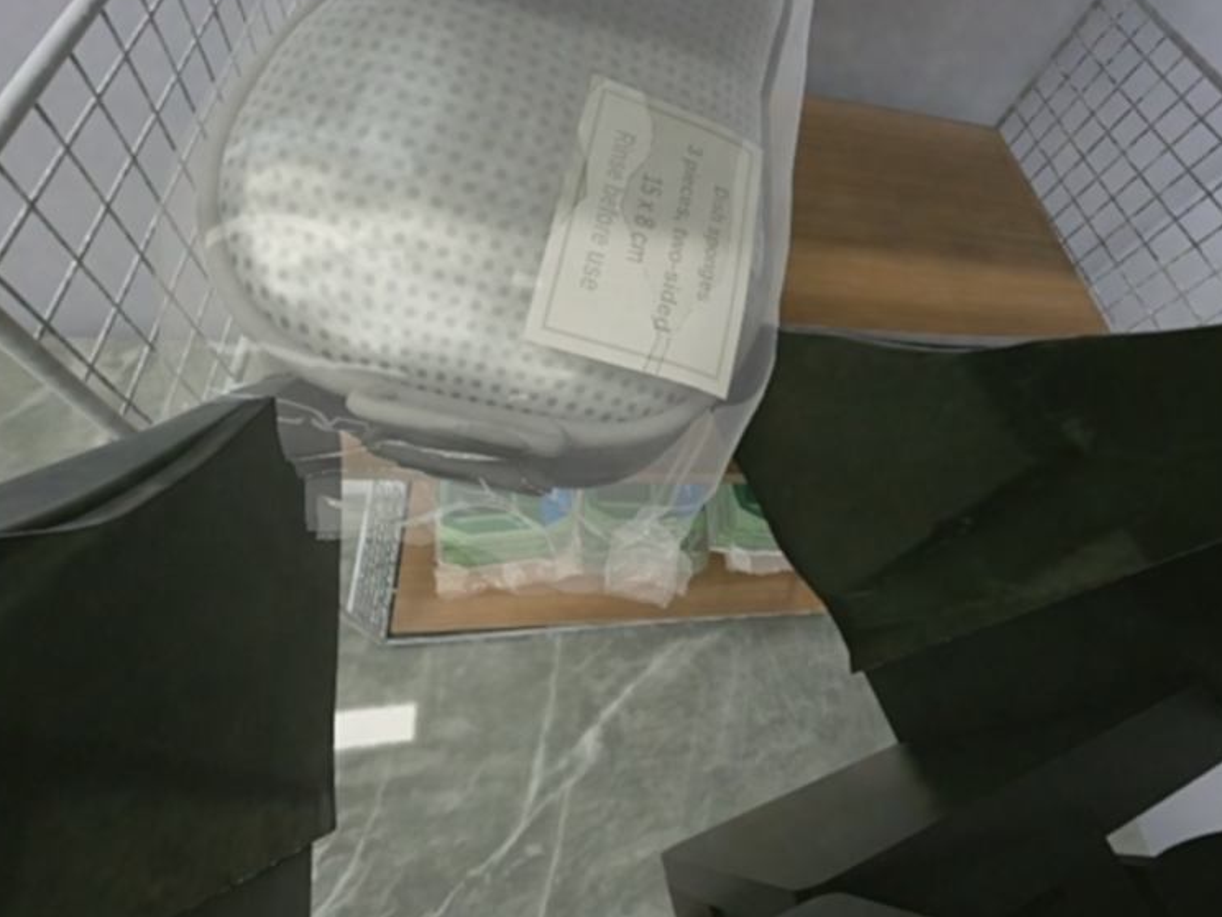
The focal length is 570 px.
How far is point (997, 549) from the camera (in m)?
0.062
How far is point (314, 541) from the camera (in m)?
0.074
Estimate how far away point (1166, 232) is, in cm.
40.7
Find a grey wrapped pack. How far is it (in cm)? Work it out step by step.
Location: (488, 270)
Edges: (180, 140), (791, 202)
Size in the image = √((791 - 180)² + (202 - 140)²) = 614 px
Physical size ≈ 8.2 cm
Depth = focal length × physical size / size in the image = 570 × 8.2 / 614 = 7.6 cm
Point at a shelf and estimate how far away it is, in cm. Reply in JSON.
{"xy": [930, 235], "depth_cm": 22.9}
